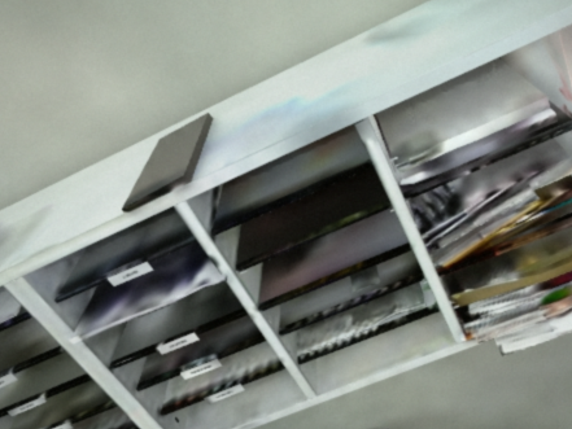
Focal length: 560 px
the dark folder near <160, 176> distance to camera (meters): 0.74
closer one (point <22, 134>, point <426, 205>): point <426, 205>
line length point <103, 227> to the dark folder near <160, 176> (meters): 0.09
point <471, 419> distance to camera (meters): 1.35
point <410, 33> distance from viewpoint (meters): 0.78
